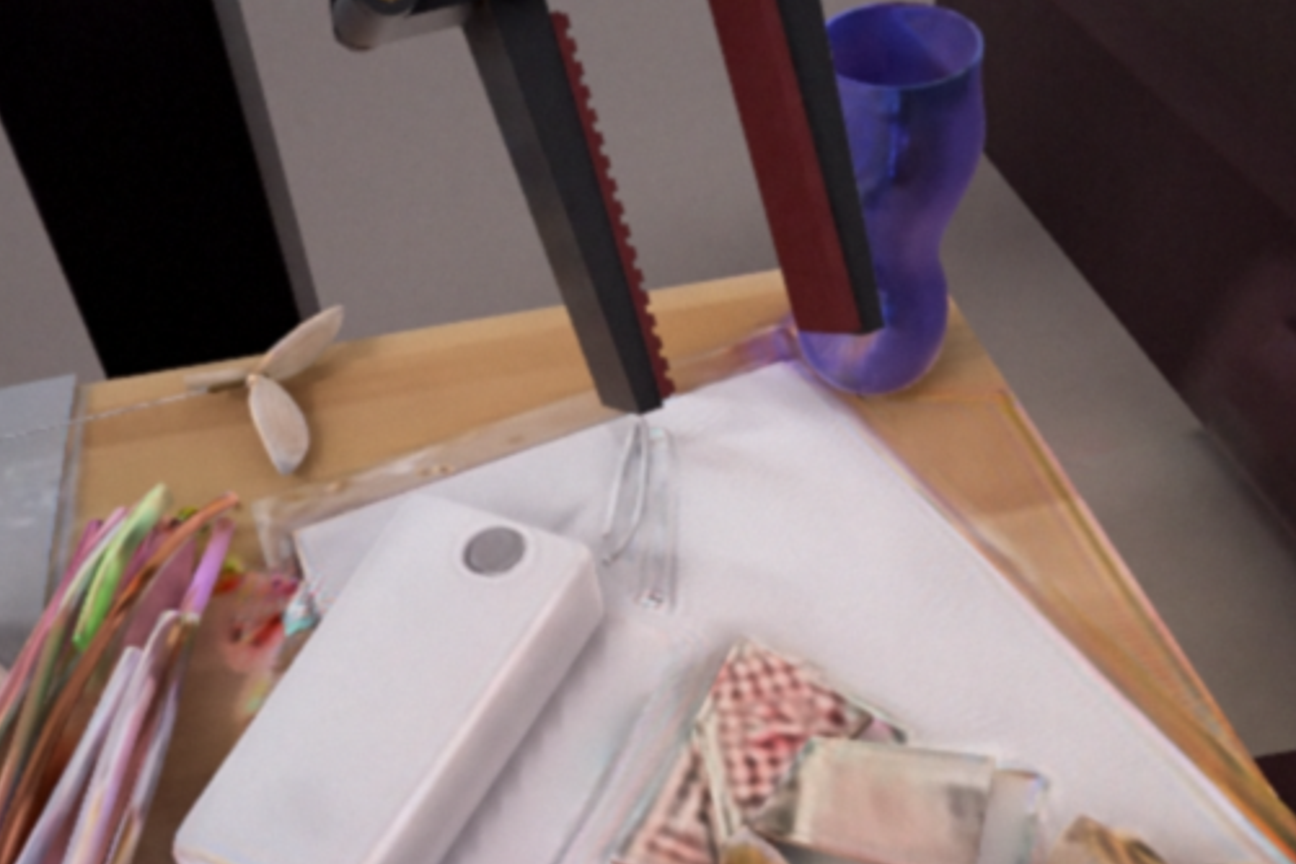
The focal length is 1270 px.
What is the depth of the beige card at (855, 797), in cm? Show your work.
True size ≈ 5.8 cm
Endpoints: (778, 782), (982, 823)
Apparent size = √((982 − 778)² + (823 − 782)²) = 208 px
Distance from the camera = focal length × true size ÷ apparent size = 1270 × 5.8 ÷ 208 = 35.4 cm
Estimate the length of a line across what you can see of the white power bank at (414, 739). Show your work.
True size ≈ 7.0 cm
Endpoints: (295, 660), (487, 788)
Apparent size = √((487 − 295)² + (788 − 660)²) = 231 px
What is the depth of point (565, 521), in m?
0.461
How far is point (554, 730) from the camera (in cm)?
39.2
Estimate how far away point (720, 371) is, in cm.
52.6
